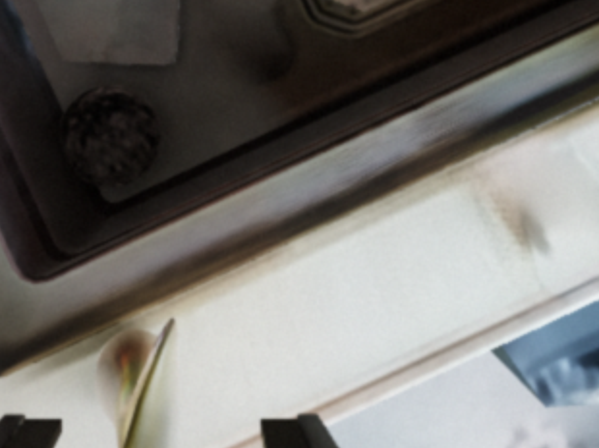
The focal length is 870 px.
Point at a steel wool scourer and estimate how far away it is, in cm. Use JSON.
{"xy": [111, 145], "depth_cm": 52.9}
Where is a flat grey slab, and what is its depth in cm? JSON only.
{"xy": [143, 26], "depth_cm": 56.3}
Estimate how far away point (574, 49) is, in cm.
35.6
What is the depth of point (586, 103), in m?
0.350
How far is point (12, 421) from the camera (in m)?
0.170
